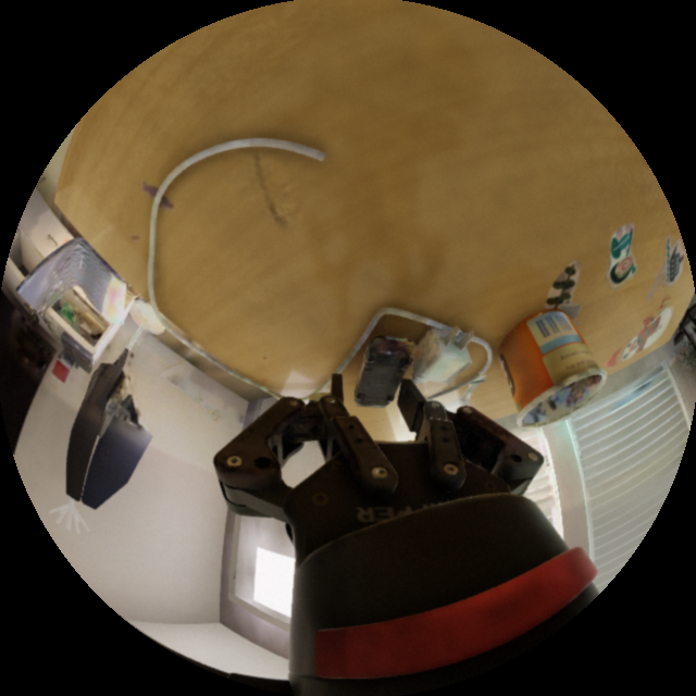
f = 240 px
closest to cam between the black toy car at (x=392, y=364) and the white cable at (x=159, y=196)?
the white cable
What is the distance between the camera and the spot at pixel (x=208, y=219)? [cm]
about 10.2 centimetres
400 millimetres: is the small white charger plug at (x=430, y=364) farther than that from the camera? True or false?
false
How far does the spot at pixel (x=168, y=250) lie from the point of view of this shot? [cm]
about 11.4 centimetres
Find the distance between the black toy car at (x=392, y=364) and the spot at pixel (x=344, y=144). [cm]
about 13.4 centimetres
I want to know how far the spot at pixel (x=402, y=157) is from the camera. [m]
about 0.080 metres
